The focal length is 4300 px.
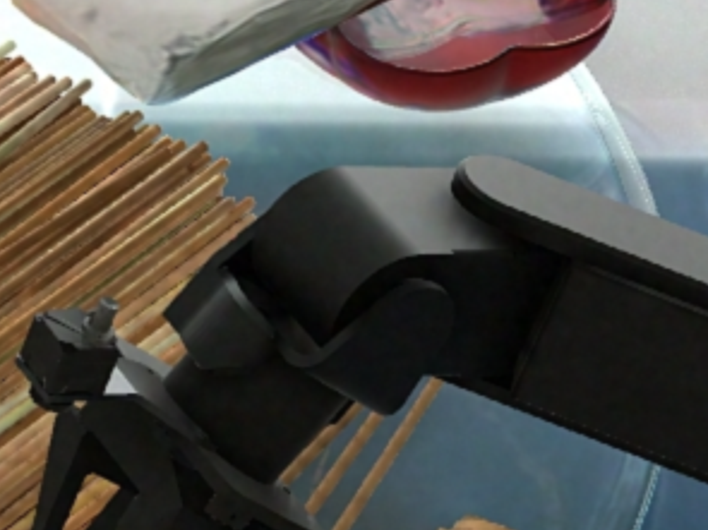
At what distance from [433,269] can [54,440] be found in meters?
0.16

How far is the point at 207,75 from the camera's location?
6.636ft

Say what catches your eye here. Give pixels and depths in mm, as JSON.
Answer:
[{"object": "white flat packet", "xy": [135, 25], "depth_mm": 2050}]

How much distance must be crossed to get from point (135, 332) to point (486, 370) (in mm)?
295

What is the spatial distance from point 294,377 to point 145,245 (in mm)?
339

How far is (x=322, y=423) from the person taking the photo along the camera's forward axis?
5.219 feet

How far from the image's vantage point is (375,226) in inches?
61.75

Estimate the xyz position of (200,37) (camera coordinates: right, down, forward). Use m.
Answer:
(-0.072, -0.108, 2.027)

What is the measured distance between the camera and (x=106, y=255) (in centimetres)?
188.1

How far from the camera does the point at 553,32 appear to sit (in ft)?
7.01

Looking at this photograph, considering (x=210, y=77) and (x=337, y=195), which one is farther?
(x=210, y=77)

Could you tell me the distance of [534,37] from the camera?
2.14m

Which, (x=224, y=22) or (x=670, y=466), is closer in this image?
(x=670, y=466)

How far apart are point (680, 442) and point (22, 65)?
475mm

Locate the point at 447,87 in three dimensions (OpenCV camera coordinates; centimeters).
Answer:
(4.4, -8.4, 204.5)

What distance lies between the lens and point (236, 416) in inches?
61.94

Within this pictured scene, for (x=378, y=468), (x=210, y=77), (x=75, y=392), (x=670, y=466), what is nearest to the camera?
(x=75, y=392)

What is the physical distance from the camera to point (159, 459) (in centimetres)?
157.5
